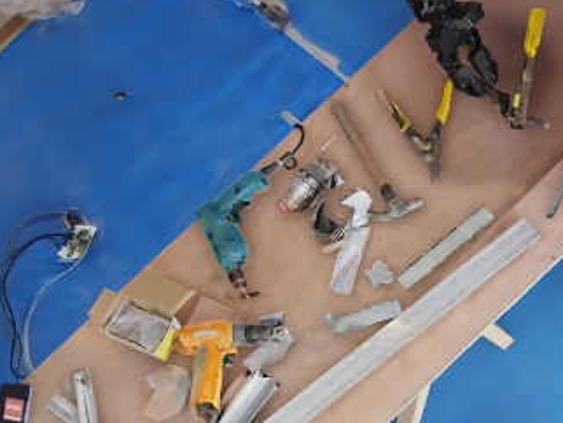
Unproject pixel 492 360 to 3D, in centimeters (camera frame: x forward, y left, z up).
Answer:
(295.9, -53.4, -38.0)

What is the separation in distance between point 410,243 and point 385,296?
0.398ft

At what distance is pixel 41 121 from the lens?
3.45 meters

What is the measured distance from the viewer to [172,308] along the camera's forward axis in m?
2.32

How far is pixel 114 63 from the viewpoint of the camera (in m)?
3.48

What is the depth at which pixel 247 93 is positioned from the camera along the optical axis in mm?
3364

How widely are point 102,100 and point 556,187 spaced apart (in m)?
1.57

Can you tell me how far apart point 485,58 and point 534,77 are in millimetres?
163

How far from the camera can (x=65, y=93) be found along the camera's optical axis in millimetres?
3468

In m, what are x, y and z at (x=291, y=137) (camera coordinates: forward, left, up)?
(2.506, -0.020, 0.161)

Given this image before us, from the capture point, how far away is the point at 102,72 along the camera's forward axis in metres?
3.47

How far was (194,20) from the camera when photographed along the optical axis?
348.3 centimetres

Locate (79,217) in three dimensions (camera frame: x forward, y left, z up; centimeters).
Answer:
(331.1, 58.5, -1.8)

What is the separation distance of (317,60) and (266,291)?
115.5cm

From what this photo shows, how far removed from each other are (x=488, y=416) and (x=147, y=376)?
0.98 m

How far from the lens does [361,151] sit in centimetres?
244.1

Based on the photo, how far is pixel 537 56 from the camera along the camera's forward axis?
247.3cm
